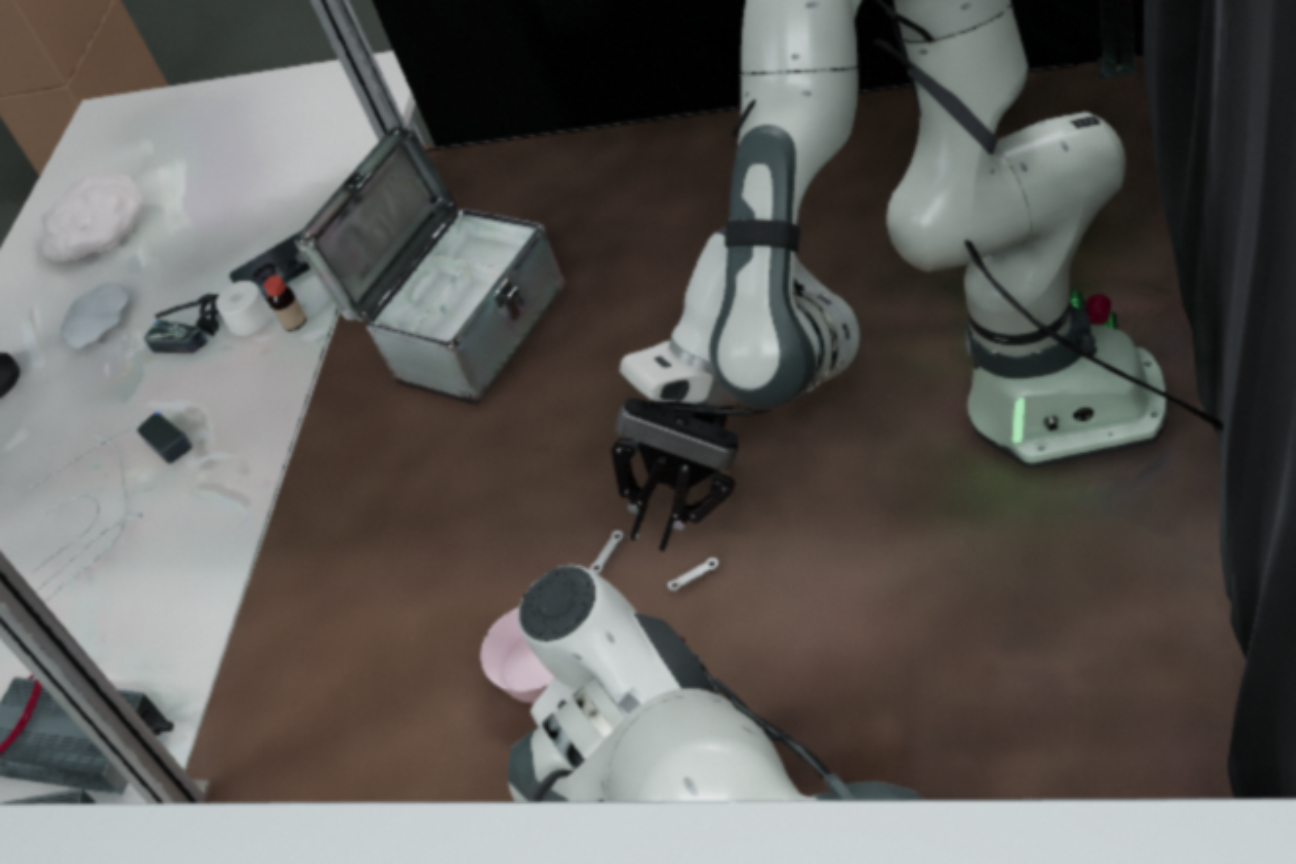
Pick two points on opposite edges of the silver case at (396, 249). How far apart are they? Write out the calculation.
Actual span ≈ 33.7 cm
Edge pixels: (328, 199), (523, 343)
Apparent span = sqrt((523 - 328)^2 + (343 - 199)^2) = 242 px
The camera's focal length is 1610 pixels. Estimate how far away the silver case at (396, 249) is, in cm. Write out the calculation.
Distance = focal length * actual span / apparent span = 1610 * 33.7 / 242 = 224.2 cm
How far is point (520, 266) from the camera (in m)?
2.234
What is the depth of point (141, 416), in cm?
241.8
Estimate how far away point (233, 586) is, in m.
2.126
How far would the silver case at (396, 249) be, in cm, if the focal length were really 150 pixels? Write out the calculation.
Distance = focal length * actual span / apparent span = 150 * 33.7 / 242 = 20.9 cm
